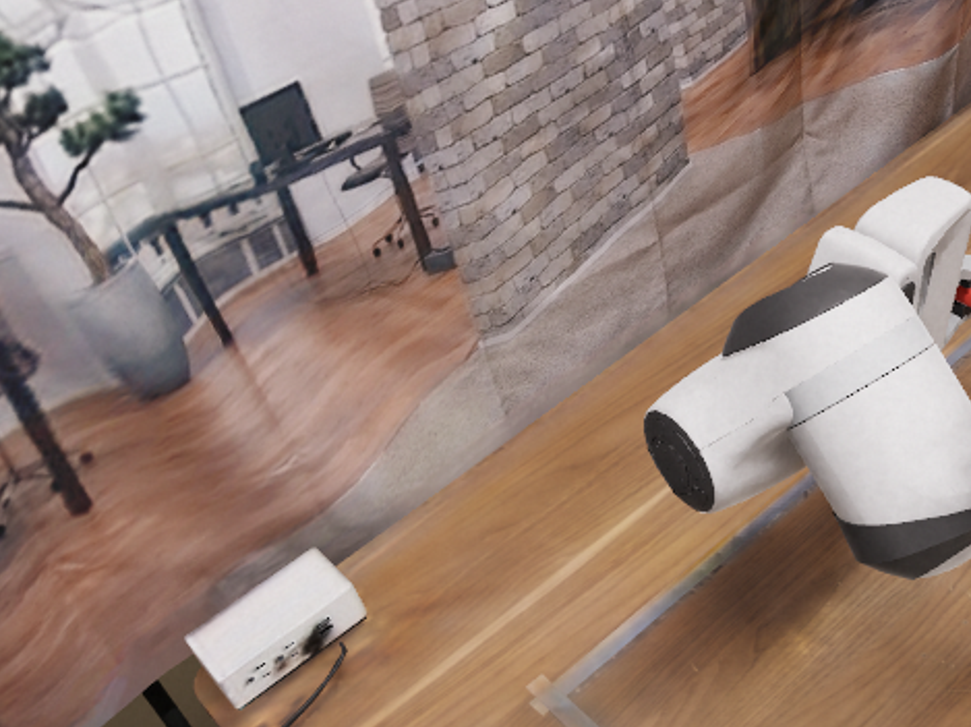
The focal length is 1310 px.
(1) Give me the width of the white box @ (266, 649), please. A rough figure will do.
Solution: around 8 cm
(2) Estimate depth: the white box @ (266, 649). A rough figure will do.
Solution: around 111 cm
